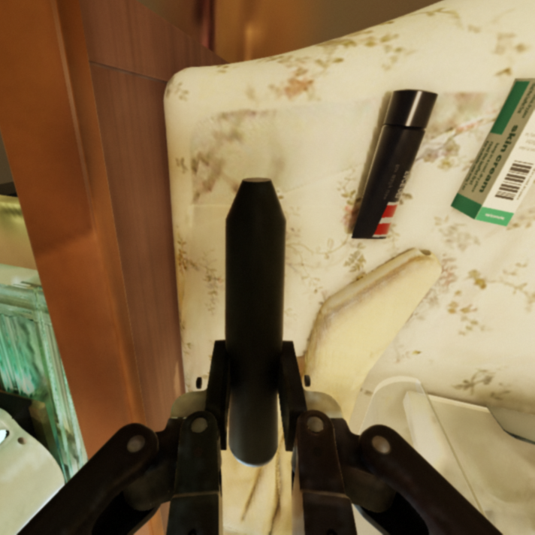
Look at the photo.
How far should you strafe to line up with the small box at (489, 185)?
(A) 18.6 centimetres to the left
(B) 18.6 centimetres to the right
(B) 18.6 centimetres to the right

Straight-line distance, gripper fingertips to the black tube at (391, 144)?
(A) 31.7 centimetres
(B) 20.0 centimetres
(B) 20.0 centimetres

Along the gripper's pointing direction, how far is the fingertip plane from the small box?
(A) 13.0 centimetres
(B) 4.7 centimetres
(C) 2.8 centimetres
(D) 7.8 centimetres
(A) 13.0 centimetres

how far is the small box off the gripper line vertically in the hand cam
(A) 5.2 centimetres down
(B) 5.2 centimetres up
(B) 5.2 centimetres up

